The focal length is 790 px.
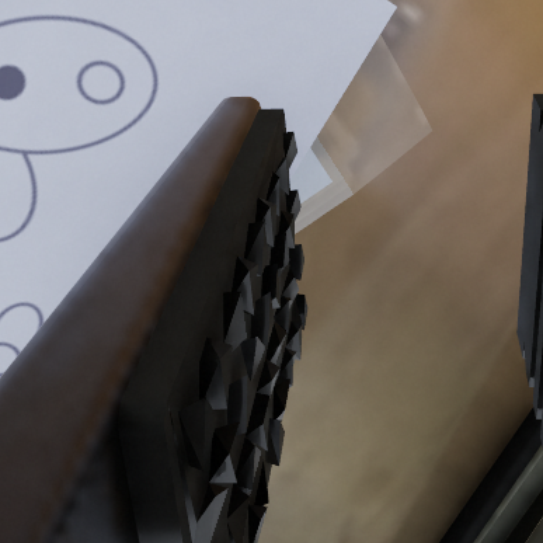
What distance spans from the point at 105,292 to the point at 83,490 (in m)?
0.01

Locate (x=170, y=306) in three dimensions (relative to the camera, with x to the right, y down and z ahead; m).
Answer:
(-0.005, 0.002, 0.041)

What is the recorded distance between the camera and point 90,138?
0.406 feet

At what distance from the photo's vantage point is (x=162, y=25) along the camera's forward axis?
0.12m

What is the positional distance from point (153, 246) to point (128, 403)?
0.01 meters

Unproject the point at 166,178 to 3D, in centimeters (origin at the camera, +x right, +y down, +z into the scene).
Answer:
(-0.7, -0.6, 5.3)

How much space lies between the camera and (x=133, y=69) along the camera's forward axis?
120 millimetres

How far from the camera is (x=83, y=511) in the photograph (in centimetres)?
3.2

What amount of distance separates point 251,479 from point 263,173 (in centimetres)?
2.1

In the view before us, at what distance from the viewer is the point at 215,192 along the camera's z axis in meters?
0.05

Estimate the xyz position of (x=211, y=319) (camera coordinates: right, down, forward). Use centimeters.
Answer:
(-0.3, 0.2, 4.3)

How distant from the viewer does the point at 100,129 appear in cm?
12.3

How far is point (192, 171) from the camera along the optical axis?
5.4 centimetres

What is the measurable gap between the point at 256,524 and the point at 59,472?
0.078 ft

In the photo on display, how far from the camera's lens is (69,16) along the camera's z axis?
114 millimetres

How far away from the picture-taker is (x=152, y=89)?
0.400 ft
